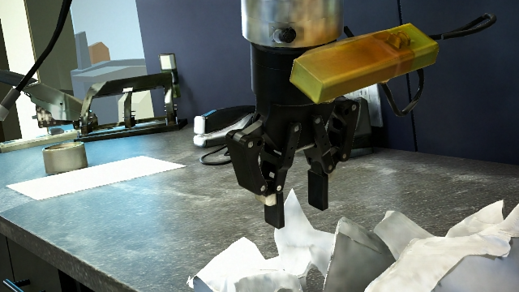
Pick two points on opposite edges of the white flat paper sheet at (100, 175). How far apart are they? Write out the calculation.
Real span ≈ 27.6 cm
Opposite edges: (21, 193), (164, 161)
Apparent span = sqrt((164 - 21)^2 + (193 - 161)^2) = 147 px
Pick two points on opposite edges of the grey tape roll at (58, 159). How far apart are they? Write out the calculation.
Real span ≈ 8.3 cm
Opposite edges: (43, 161), (85, 153)
Apparent span = sqrt((85 - 43)^2 + (161 - 153)^2) = 43 px
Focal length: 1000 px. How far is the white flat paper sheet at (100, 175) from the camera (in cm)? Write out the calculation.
Distance = focal length * real span / apparent span = 1000 * 27.6 / 147 = 187.8 cm
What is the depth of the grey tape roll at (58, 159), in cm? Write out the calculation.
Distance = focal length * real span / apparent span = 1000 * 8.3 / 43 = 193.0 cm
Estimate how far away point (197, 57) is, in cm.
235.3
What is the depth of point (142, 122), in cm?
242.0
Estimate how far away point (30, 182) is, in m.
1.915
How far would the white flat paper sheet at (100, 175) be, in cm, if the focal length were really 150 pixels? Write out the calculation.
Distance = focal length * real span / apparent span = 150 * 27.6 / 147 = 28.2 cm
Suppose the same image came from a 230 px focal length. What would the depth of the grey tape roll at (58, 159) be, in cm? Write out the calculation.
Distance = focal length * real span / apparent span = 230 * 8.3 / 43 = 44.4 cm
